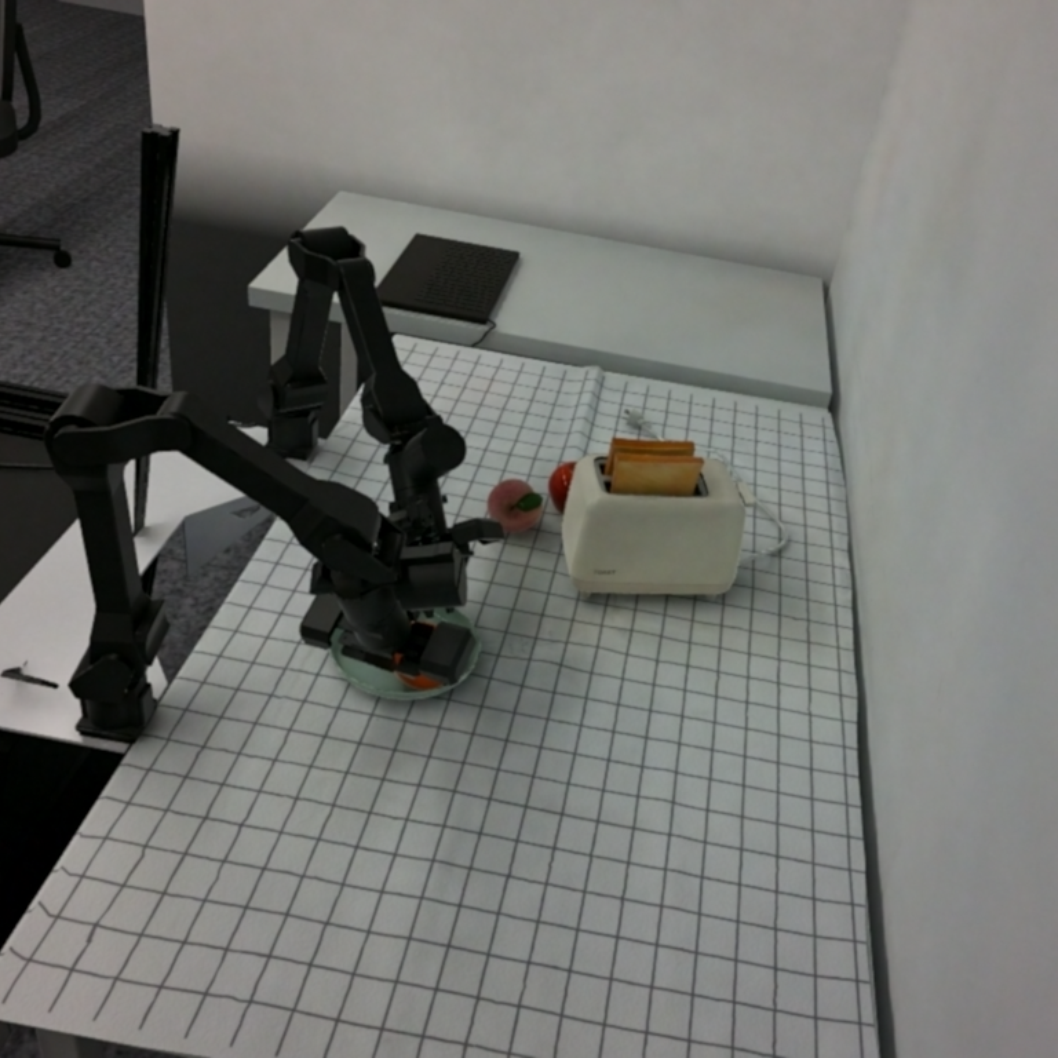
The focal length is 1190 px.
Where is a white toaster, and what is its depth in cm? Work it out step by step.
Pixel: (707, 543)
Edge pixels: (560, 525), (743, 527)
Size in the image = sqrt((743 - 560)^2 + (527 - 525)^2) = 183 px
Real size: about 25.0 cm
Distance from the camera = focal length * real size / size in the image = 1190 * 25.0 / 183 = 162.6 cm
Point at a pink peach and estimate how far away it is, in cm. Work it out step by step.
Pixel: (502, 506)
Edge pixels: (494, 486), (532, 524)
Size in the image = sqrt((532 - 494)^2 + (524 - 486)^2) = 54 px
Real size: about 7.6 cm
Distance from the camera = focal length * real size / size in the image = 1190 * 7.6 / 54 = 167.5 cm
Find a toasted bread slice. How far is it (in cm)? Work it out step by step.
Pixel: (648, 470)
Edge pixels: (613, 473), (698, 476)
Size in the image = sqrt((698 - 613)^2 + (476 - 473)^2) = 85 px
Real size: about 11.2 cm
Distance from the camera = focal length * real size / size in the image = 1190 * 11.2 / 85 = 156.8 cm
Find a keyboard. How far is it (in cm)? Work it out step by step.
Pixel: (456, 294)
Edge pixels: (390, 268), (503, 289)
Size in the image = sqrt((503 - 390)^2 + (289 - 268)^2) = 115 px
Real size: about 22.2 cm
Distance from the camera = focal length * real size / size in the image = 1190 * 22.2 / 115 = 229.7 cm
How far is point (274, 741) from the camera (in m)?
1.303
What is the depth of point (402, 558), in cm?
116.4
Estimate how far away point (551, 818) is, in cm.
127.0
